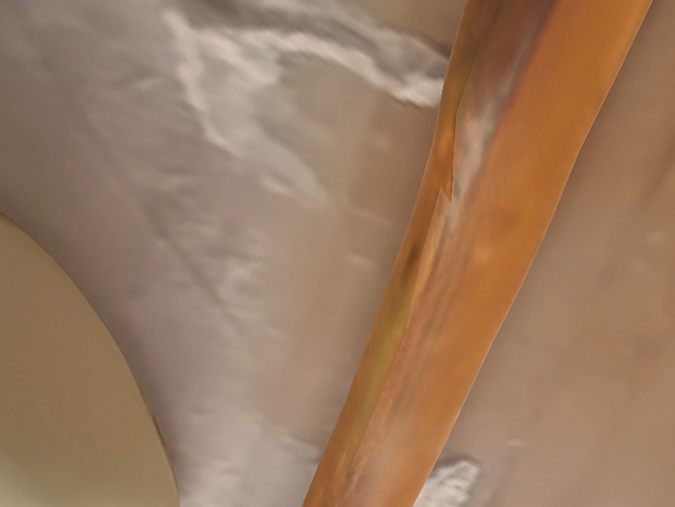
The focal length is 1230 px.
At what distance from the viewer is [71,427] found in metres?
0.24

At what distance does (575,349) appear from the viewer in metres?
0.26

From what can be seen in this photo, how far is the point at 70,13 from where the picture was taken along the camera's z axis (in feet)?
0.75

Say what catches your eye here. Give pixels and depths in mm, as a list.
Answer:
- pale oval dough ball (25, 452): 238 mm

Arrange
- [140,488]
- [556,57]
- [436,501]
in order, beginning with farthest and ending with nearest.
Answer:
[436,501], [140,488], [556,57]

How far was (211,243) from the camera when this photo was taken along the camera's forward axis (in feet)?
0.83

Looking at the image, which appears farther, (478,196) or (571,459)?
(571,459)

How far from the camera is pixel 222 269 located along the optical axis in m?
0.26

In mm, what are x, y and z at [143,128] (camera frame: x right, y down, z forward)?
(-38, -25, 239)

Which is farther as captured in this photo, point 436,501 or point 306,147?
point 436,501

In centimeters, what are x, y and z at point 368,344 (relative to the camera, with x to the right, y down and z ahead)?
(0.6, 1.8, 24.6)

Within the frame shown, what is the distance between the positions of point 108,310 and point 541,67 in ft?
0.35

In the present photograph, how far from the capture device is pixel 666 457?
275 millimetres

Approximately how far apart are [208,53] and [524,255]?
0.07m

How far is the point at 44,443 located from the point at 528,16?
0.403 feet

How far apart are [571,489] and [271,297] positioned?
83 mm

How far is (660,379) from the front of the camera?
10.41 inches

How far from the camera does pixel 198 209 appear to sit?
0.25m
